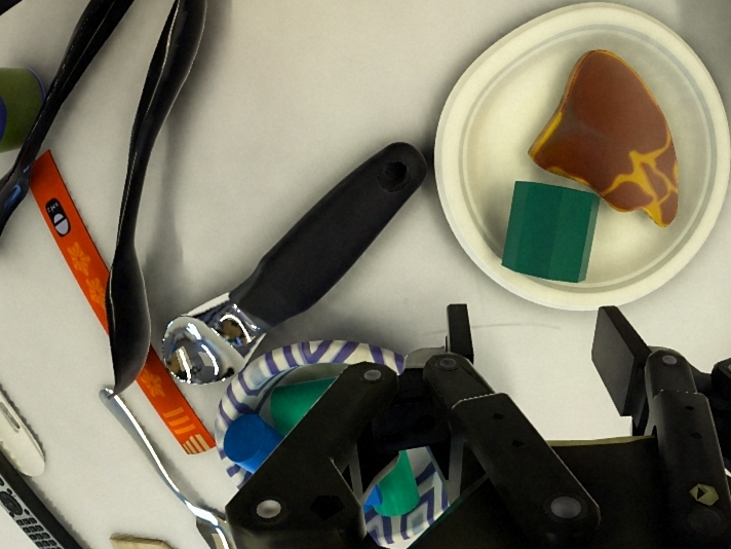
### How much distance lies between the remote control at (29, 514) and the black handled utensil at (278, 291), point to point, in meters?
My estimate is 0.365 meters.

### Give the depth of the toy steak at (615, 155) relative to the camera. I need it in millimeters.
About 212 millimeters from the camera.

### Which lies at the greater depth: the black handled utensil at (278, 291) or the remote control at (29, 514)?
The remote control is the farther one.

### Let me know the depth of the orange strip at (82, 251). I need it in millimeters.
About 277 millimeters.

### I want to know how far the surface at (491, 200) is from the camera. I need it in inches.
Maybe 9.4 inches.

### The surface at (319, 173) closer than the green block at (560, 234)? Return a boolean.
false

